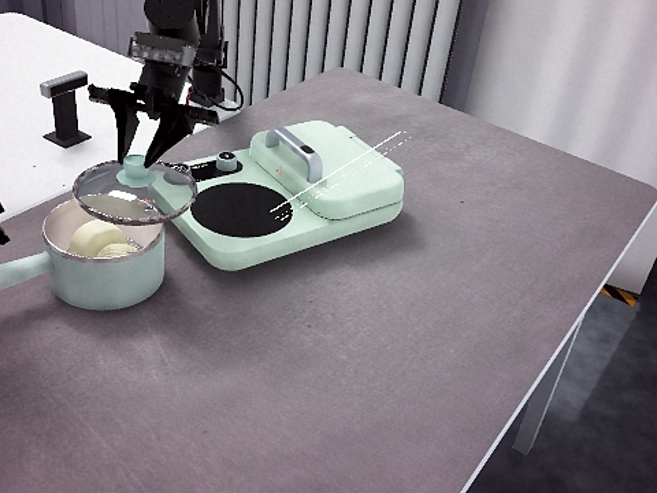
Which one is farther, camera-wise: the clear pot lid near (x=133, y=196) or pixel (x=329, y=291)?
pixel (x=329, y=291)
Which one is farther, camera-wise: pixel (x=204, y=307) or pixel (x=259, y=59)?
pixel (x=259, y=59)
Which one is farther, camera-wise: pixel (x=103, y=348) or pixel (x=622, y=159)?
pixel (x=622, y=159)
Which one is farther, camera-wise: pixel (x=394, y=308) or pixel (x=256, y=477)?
pixel (x=394, y=308)
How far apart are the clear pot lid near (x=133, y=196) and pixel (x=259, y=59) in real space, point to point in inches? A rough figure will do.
73
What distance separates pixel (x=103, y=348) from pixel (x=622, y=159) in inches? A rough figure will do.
71
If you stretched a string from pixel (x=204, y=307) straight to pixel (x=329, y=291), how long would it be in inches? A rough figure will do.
7
